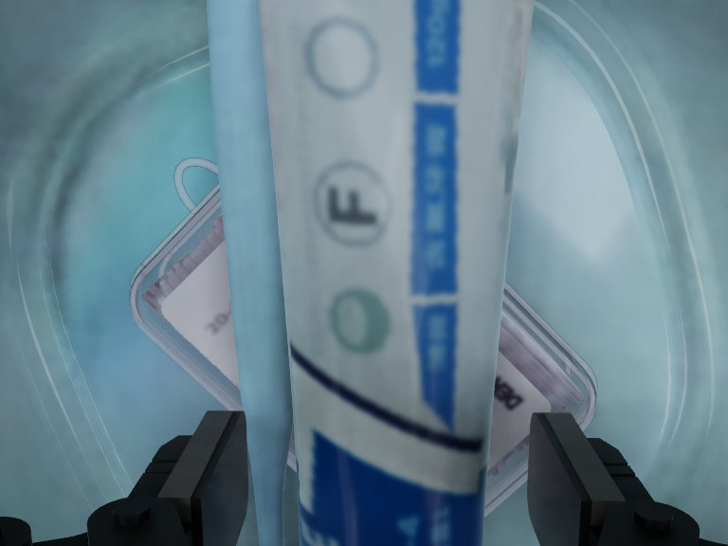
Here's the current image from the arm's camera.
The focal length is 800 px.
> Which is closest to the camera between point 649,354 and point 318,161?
point 318,161
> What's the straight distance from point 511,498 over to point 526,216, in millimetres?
73 millimeters
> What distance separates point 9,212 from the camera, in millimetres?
194 millimeters
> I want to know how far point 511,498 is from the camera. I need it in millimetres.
206 millimeters
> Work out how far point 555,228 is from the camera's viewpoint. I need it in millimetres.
191 millimeters
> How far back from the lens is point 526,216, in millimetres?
191 millimeters
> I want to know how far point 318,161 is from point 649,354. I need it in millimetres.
105 millimeters
